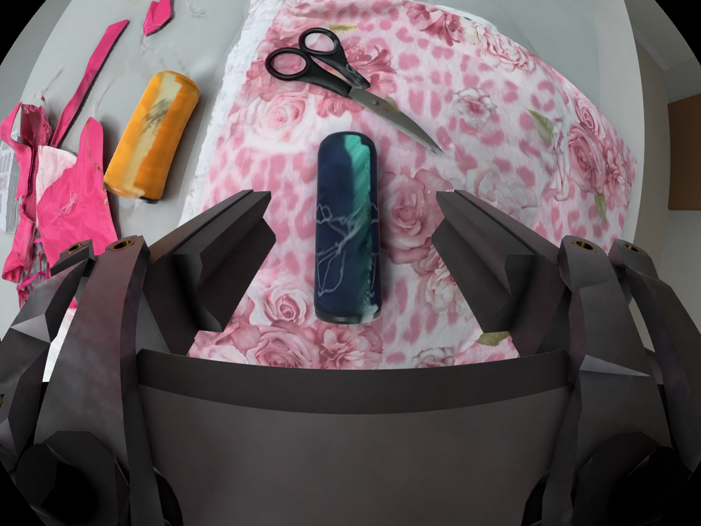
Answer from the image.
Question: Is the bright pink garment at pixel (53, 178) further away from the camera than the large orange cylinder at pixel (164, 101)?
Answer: Yes

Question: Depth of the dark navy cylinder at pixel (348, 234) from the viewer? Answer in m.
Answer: 0.140 meters

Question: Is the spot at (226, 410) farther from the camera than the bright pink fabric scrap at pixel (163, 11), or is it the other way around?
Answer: The bright pink fabric scrap at pixel (163, 11)

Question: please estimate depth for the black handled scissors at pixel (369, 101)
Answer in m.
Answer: 0.160 meters

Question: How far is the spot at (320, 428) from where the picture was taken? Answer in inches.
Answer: 0.8 inches

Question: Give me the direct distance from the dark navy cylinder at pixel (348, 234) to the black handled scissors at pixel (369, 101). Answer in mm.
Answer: 94 millimeters

